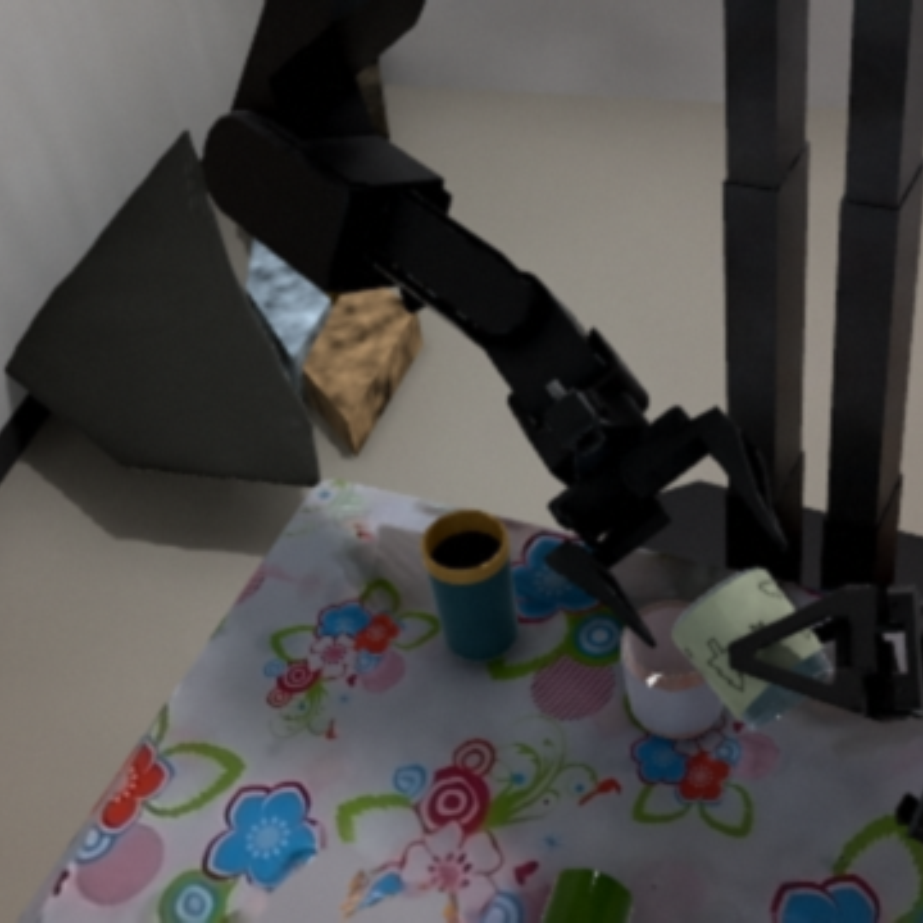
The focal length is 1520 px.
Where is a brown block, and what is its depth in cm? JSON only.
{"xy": [373, 321], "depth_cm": 257.0}
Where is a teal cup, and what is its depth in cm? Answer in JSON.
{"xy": [483, 560], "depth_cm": 114.3}
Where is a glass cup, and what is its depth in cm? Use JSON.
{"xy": [719, 621], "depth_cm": 85.4}
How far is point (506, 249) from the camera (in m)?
2.797
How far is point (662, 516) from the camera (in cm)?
95.3
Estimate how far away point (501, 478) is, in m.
2.358
